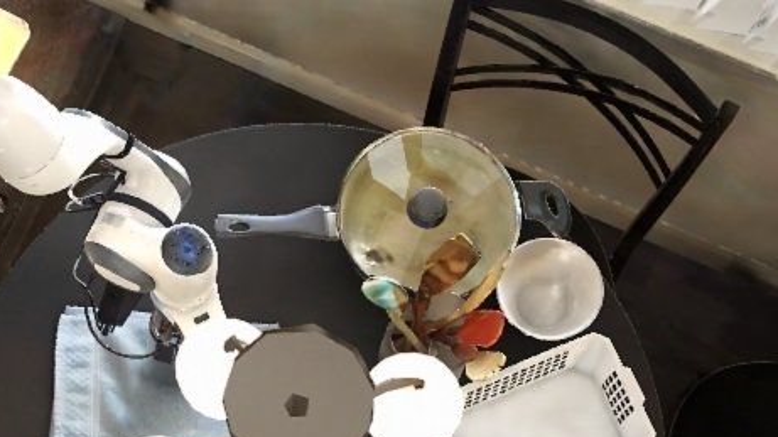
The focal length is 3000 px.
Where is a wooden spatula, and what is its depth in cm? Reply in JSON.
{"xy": [478, 296], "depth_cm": 429.8}
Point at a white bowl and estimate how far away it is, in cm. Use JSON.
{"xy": [564, 296], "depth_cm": 449.1}
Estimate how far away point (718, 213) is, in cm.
512.0
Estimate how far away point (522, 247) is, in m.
4.43
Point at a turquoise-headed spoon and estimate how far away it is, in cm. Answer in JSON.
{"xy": [377, 285], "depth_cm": 425.7}
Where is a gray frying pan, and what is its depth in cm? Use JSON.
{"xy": [324, 226], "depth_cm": 446.1}
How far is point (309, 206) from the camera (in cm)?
453.8
